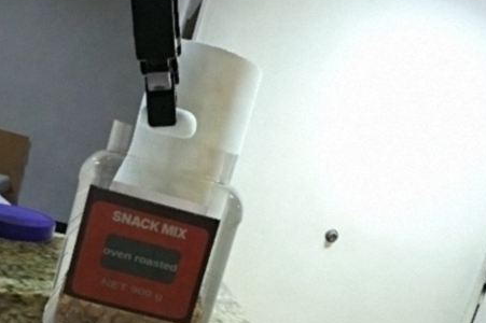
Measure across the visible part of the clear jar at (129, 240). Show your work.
True size ≈ 11.9 cm
Endpoints: (68, 225), (226, 265)
Size in the image = √((226 − 68)² + (265 − 225)²) = 163 px
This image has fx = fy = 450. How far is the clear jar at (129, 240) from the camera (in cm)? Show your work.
Distance = focal length × true size / size in the image = 450 × 11.9 / 163 = 32.9 cm
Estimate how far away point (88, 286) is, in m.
0.322
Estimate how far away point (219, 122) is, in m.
0.509
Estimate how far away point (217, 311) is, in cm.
50.5
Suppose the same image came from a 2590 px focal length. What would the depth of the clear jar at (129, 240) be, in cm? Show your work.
Distance = focal length × true size / size in the image = 2590 × 11.9 / 163 = 189.1 cm
